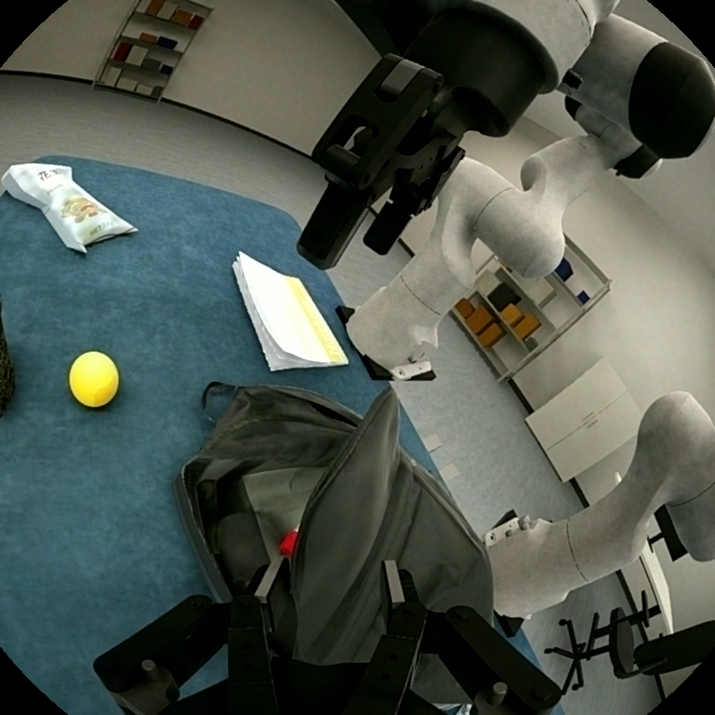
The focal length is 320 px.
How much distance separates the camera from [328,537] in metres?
0.149

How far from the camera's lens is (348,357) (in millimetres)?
545

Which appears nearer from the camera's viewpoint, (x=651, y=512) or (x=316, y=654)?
(x=316, y=654)

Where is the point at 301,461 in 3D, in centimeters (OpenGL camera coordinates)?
(-6.0, -11.1, -32.4)

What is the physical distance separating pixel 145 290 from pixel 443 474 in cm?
58.0

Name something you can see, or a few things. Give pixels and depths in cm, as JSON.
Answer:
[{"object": "white nut snack bag", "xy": [89, 216], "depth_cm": 30.7}]

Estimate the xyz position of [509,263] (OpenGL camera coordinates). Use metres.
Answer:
(0.231, 0.142, -0.428)

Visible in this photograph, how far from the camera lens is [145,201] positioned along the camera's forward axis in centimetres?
46.0

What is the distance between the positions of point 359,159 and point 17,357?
35.5cm

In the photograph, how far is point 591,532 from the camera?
0.285m

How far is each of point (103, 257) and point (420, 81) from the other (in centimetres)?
45.2

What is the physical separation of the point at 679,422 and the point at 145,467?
563 millimetres

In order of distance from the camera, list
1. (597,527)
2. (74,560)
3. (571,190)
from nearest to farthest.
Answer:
1. (74,560)
2. (597,527)
3. (571,190)

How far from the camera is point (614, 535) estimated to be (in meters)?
0.256

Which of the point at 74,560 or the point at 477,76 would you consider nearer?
the point at 477,76

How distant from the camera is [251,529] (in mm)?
257

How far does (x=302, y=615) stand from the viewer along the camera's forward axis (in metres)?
0.137

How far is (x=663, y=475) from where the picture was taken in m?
0.227
